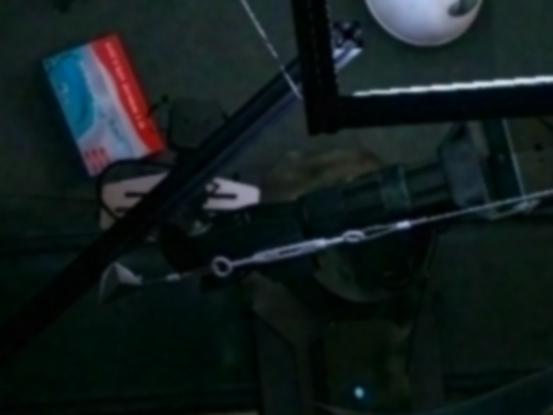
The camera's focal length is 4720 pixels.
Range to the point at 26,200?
4.54 m
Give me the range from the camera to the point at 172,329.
4.55 m
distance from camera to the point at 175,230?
4.31 m
